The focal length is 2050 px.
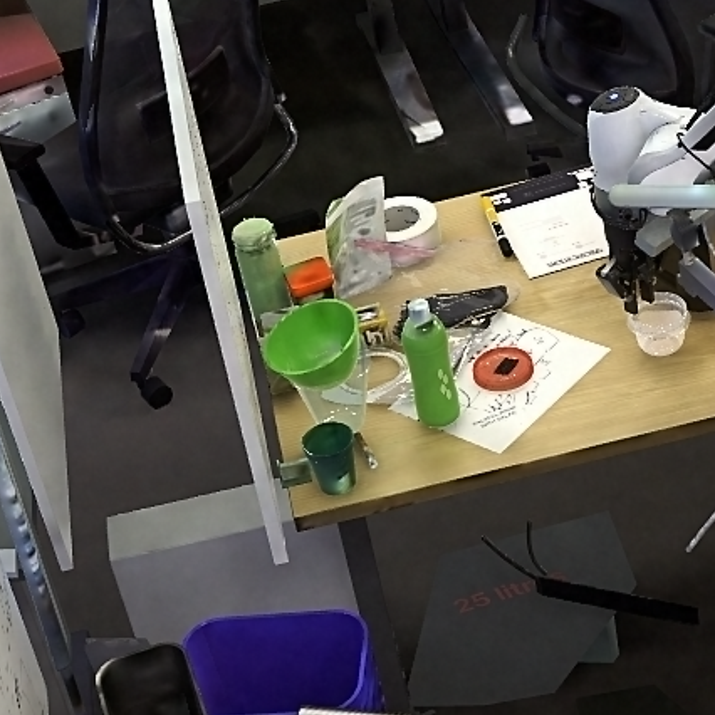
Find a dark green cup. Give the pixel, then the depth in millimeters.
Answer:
(333,479), 2959 millimeters

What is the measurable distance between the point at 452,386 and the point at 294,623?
1.392 feet

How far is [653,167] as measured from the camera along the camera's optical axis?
2.734 m

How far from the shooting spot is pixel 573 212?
345.5 cm

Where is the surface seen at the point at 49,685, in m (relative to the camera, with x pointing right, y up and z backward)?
(-0.517, -0.551, -3.445)

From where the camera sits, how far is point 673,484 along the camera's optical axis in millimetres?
3995

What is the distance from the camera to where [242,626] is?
3077mm

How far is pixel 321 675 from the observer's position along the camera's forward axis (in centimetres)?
311.6

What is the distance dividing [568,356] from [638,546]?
2.744 ft

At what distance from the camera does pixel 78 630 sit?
155.99 inches

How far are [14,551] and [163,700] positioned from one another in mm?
384

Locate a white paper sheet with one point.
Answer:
(479, 425)

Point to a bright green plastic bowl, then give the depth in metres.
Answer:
[334,324], 3.059 metres

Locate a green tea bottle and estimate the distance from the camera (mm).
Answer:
[430,407], 3037 mm

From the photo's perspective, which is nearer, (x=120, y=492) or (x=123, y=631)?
(x=123, y=631)

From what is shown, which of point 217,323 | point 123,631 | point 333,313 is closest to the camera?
point 217,323

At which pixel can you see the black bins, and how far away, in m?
[160, 700], 2.752 m

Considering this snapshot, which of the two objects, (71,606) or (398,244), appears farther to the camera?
(71,606)

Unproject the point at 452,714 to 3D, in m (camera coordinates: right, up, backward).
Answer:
(0.166, -0.626, -3.620)

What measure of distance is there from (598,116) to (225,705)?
3.504 ft

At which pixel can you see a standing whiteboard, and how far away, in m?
(222, 314), 2.772 m

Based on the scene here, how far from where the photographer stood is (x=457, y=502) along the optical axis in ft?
13.331

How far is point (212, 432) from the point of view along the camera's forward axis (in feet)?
14.382
